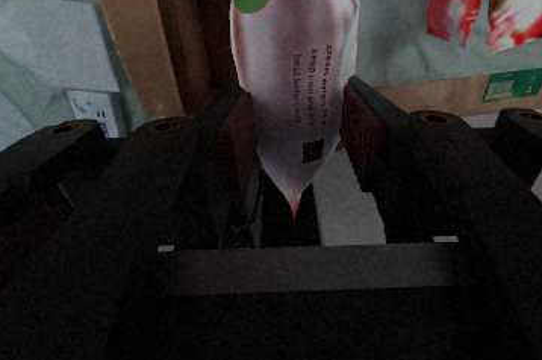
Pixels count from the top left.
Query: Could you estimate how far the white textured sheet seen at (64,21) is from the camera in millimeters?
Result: 343 mm
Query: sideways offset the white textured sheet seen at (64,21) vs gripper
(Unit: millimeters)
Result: Left 332 mm
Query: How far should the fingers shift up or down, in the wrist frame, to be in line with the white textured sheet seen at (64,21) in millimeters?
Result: Up 28 mm
